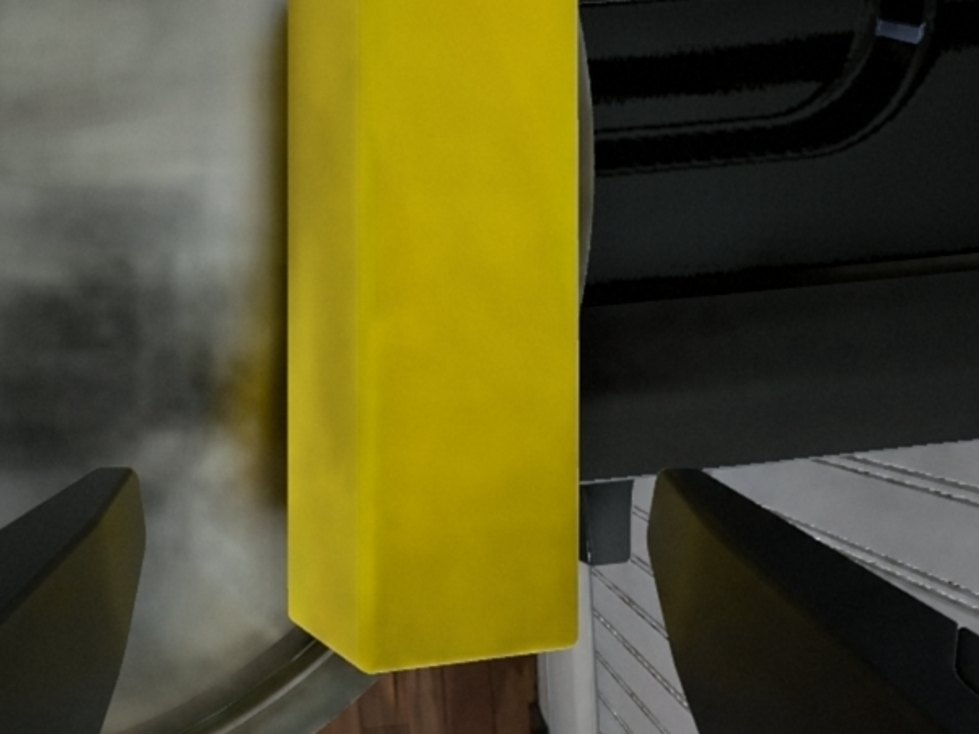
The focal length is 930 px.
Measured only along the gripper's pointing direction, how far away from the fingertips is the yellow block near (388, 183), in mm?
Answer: 11
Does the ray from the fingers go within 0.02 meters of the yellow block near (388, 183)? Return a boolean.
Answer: false
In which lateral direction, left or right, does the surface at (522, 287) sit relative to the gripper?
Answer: right
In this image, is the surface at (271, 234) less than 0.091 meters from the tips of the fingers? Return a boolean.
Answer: true
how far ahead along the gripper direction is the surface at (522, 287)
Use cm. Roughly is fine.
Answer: 1
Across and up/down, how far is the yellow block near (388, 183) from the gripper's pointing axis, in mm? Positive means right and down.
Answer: (-1, -34)
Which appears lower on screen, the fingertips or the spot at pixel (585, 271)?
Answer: the fingertips
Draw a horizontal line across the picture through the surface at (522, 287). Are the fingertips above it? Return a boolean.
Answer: false
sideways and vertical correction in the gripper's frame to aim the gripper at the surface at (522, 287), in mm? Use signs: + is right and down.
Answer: (14, -22)
